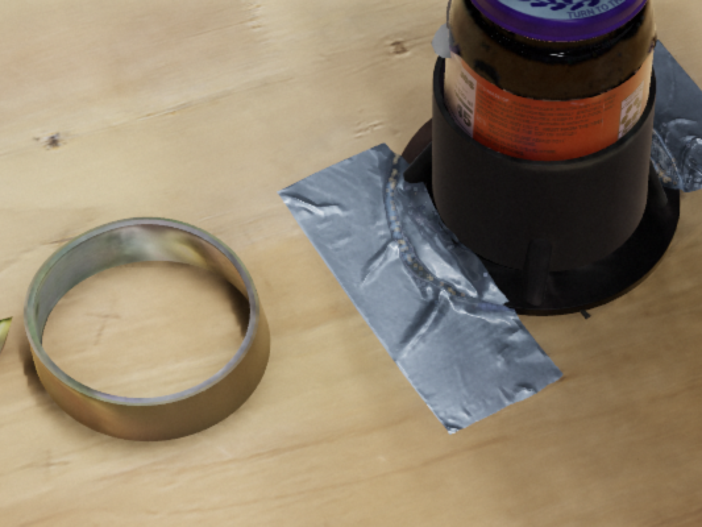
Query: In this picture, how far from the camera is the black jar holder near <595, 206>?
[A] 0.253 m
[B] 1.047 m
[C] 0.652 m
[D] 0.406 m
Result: [B]
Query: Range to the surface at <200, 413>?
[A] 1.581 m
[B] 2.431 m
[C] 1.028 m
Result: [C]
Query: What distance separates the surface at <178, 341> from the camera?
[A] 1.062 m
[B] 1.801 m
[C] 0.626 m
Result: [A]
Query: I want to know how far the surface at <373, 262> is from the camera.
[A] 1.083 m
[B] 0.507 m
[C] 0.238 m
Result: [A]
